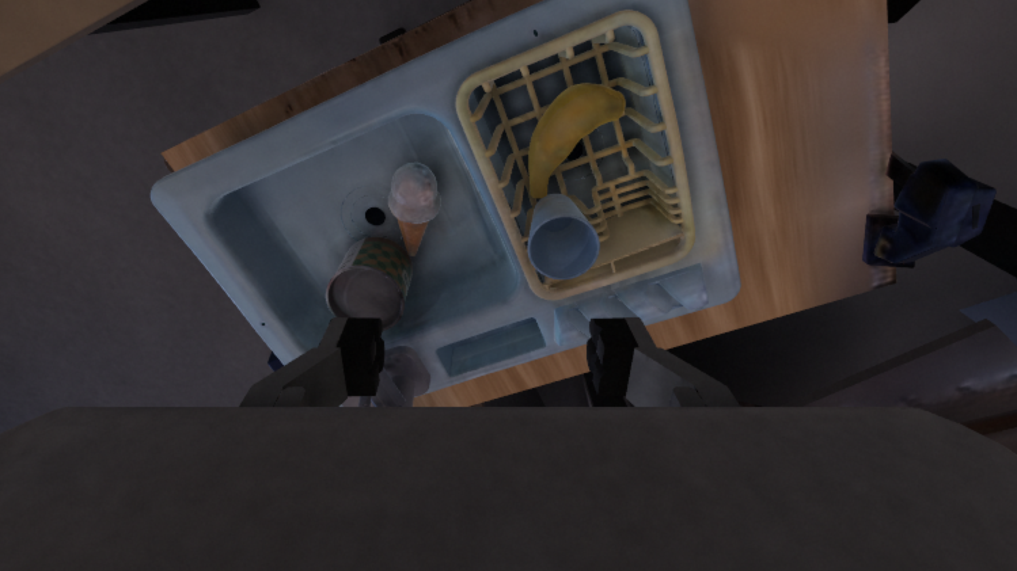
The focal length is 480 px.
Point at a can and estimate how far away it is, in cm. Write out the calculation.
Position in the image: (384, 258)
Edge pixels: (349, 250), (411, 275)
Span in pixels = √((411 − 349)² + (275 − 250)²) = 67 px
Physical span ≈ 5.9 cm
Distance = focal length × physical span ÷ span in pixels = 480 × 5.9 ÷ 67 = 42.3 cm
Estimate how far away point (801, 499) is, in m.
0.081
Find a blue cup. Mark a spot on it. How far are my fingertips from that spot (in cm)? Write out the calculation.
Where the fingertips would meet: at (485, 334), depth ≈ 15.3 cm
Blue cup: at (556, 243), depth ≈ 37.8 cm
Forward = object depth − fingertip depth = 37.8 − 15.3 = 22.5 cm
Right of the fingertips ≈ 6.0 cm
Down from the fingertips ≈ -3.1 cm
Total distance = √(forward² + right² + down²) = √(22.5² + 6.0² + (-3.1)²) = 23.5 cm
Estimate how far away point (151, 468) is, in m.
0.086
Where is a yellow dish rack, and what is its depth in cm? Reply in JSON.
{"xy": [626, 235], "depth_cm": 37.7}
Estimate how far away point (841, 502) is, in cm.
8.1
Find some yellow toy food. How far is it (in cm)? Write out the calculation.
Position in the image: (580, 107)
Edge pixels: (528, 170), (607, 86)
Span in pixels = √((607 − 528)² + (170 − 86)²) = 115 px
Physical span ≈ 8.1 cm
Distance = focal length × physical span ÷ span in pixels = 480 × 8.1 ÷ 115 = 33.8 cm
